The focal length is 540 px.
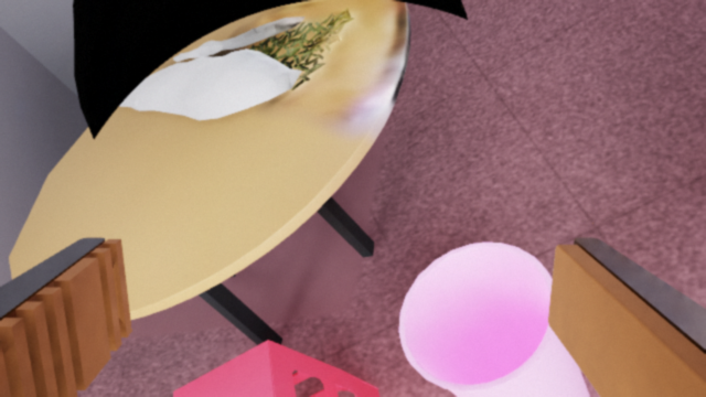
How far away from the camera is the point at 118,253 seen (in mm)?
83

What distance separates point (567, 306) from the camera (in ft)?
0.26

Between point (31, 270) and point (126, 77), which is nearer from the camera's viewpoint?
point (126, 77)

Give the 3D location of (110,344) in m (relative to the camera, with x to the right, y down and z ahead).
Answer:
(-0.037, 0.022, 0.082)

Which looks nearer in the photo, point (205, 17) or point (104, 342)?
point (205, 17)

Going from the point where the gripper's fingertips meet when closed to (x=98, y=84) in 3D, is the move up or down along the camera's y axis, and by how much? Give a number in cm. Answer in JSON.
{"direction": "up", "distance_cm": 1.7}

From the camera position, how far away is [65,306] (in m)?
0.07

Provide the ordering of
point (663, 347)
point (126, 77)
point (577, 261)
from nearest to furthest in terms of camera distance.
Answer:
point (126, 77), point (663, 347), point (577, 261)

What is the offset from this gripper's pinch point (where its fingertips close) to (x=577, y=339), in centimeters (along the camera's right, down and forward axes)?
(3.4, 0.6, -1.0)

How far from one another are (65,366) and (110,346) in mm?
15

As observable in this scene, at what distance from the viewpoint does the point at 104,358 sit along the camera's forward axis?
7.8 cm

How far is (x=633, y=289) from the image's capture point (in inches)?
2.65

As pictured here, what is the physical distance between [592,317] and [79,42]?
7.2 centimetres

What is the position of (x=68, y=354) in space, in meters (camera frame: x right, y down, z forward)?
(-0.036, 0.020, 0.069)

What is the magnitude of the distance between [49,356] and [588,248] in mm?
75

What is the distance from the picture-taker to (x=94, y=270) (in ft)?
0.25

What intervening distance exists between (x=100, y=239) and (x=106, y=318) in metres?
0.01

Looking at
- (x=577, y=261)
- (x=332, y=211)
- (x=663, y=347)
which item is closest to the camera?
(x=663, y=347)

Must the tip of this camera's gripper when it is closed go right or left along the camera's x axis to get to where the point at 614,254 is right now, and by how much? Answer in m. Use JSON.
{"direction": "right", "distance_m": 0.041}

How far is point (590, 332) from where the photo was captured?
0.07m

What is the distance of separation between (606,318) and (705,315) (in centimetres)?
1.1

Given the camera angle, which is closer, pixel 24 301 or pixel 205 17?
pixel 205 17

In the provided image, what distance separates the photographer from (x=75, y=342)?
71 mm

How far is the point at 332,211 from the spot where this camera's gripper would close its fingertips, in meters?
1.64

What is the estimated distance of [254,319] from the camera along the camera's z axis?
68.31 inches

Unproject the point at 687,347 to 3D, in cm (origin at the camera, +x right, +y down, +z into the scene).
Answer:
(3.4, 1.5, 5.5)
